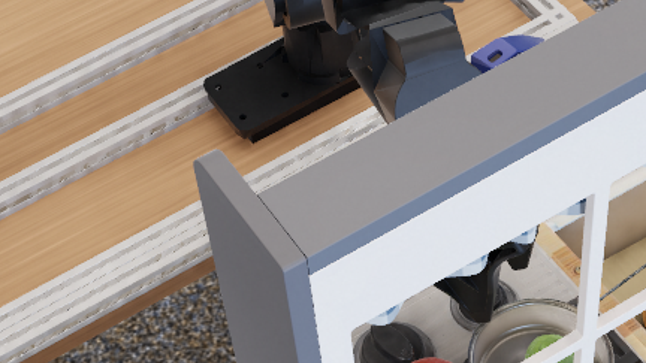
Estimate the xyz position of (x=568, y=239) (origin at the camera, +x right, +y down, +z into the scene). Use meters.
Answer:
(0.192, 0.046, 1.290)

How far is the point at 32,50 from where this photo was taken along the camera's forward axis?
1419mm

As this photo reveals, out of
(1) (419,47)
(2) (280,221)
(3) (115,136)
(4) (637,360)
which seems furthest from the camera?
(3) (115,136)

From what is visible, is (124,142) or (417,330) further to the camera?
(124,142)

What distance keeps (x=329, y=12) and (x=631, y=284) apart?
1.516ft

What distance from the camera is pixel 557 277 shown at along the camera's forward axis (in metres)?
1.213

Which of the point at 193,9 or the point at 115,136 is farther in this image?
the point at 193,9

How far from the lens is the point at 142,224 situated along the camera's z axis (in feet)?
4.232

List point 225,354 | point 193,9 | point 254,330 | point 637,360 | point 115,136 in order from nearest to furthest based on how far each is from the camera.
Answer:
point 254,330 → point 637,360 → point 115,136 → point 193,9 → point 225,354

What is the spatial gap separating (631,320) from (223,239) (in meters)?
0.599

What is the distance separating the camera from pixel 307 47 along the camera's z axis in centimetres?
130.8

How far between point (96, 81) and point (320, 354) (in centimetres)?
76.3

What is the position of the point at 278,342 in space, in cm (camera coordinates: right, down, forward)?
(-1.8, 6.6, 66.7)

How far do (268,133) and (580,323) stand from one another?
1.948ft

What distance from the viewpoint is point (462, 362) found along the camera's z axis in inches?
46.21

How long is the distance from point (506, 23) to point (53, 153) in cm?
39.6

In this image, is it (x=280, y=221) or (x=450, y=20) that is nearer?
(x=280, y=221)

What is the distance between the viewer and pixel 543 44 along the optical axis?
0.665 m

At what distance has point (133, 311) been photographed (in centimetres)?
126.3

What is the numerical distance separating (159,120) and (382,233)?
0.727 m

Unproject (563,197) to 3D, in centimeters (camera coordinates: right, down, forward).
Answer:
(9.9, 0.7, 68.2)

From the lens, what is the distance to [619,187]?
1291 mm

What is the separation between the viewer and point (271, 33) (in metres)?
1.409
